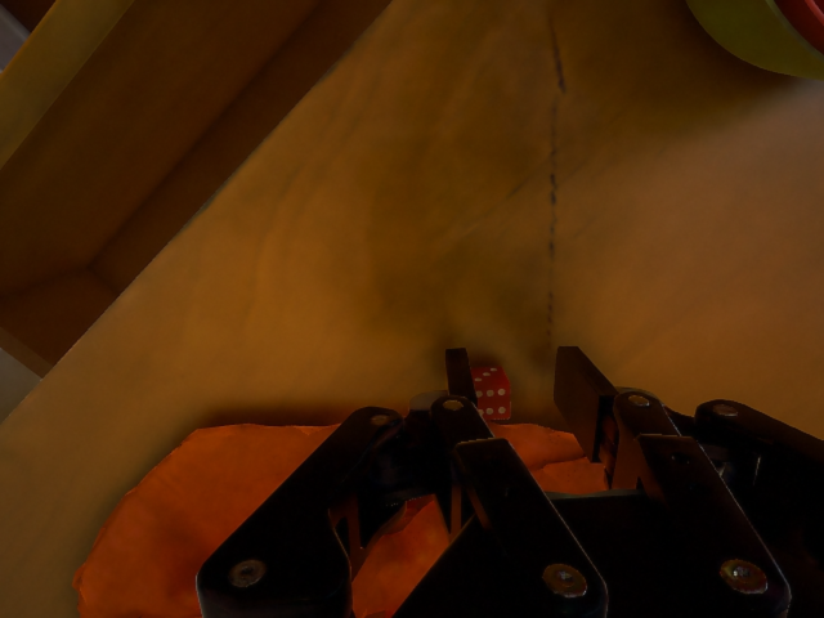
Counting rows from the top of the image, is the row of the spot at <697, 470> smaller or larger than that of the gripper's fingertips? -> Larger
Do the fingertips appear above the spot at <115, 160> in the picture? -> No
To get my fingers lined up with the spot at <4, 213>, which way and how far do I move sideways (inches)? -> Left 9 inches
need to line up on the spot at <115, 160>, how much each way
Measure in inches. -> Left 8 inches and up 3 inches
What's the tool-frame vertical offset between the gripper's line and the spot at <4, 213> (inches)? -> Up 2 inches
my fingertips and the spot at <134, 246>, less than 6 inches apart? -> No
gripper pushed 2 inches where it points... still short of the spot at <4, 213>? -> Yes
